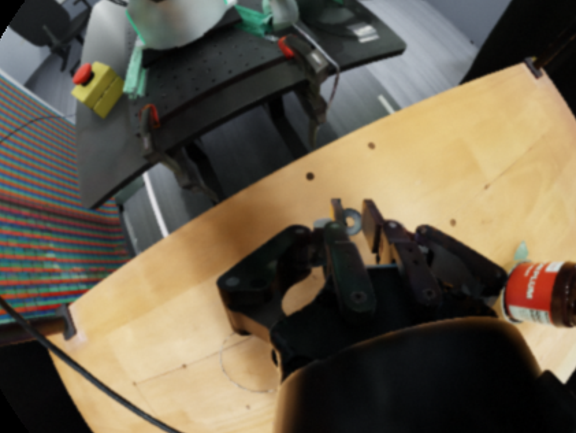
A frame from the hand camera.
If I'm looking through this camera, how far away is point (x=238, y=155) in centimeters?
=> Maybe 120.0 cm.
Distance between point (x=238, y=155) and point (x=181, y=73) please
Use centimeters.
=> Around 90.5 cm, point to point.
what is distance of point (x=255, y=110) to the camera
Use centimeters.
=> I'd estimate 123.9 cm.
Depth estimate for point (x=196, y=59), please. Use centimeters.
=> The depth is 30.7 cm.
